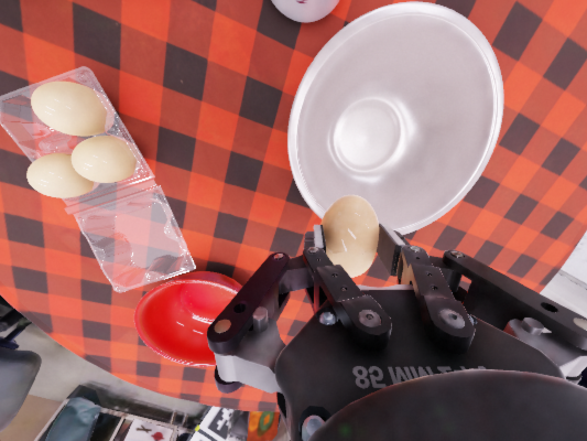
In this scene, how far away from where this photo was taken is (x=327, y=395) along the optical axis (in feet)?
0.191

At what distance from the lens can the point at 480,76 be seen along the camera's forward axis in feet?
0.615

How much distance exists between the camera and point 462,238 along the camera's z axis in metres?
0.339

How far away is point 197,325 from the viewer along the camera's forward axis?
374mm

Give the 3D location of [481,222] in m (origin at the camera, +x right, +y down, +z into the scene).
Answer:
(0.290, 0.002, 0.328)

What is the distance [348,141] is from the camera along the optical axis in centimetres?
27.0

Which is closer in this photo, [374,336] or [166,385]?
[374,336]

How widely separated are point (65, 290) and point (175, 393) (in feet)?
0.931

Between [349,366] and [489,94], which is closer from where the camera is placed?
[349,366]

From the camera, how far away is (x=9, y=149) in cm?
26.3

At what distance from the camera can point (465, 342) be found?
2.50 inches

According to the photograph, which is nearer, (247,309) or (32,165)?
(247,309)

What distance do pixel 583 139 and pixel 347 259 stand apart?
0.401 m

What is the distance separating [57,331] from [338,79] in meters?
0.547

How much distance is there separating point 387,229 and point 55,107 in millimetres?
277

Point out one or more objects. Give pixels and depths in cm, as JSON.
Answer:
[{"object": "bowl", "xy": [422, 95], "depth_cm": 23.8}, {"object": "egg", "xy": [345, 218], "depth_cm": 14.7}]

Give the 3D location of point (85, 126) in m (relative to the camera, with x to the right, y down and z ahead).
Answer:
(-0.186, -0.085, 0.210)

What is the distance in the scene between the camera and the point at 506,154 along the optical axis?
287 mm
